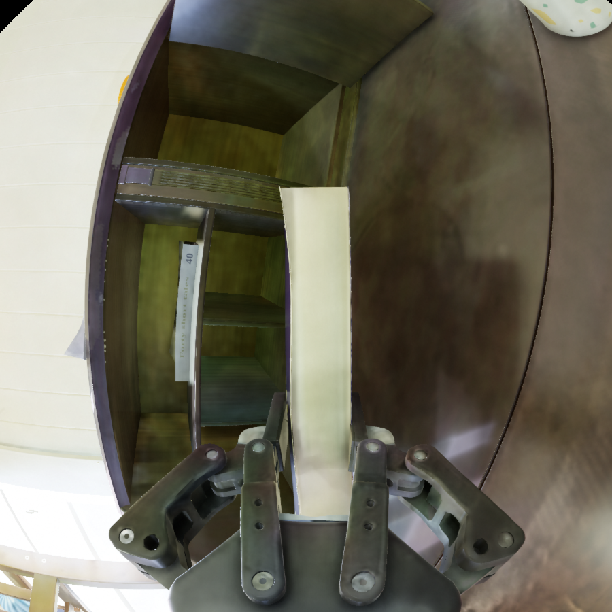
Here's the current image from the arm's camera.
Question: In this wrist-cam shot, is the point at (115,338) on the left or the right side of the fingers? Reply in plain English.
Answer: Hmm, left.

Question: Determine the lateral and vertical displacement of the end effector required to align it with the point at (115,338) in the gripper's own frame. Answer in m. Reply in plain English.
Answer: Aligning the claw with the point at (115,338) in gripper coordinates takes 0.236 m to the left and 0.023 m down.

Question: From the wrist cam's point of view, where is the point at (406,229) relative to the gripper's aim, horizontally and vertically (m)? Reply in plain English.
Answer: Needs 0.069 m to the right and 0.087 m up to point at the point at (406,229).

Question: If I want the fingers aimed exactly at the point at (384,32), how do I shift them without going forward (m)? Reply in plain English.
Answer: Move the gripper 0.066 m to the right and 0.299 m up.

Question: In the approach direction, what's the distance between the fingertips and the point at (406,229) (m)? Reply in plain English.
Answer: 0.098 m in the pointing direction.

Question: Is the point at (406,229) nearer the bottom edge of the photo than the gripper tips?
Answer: No.

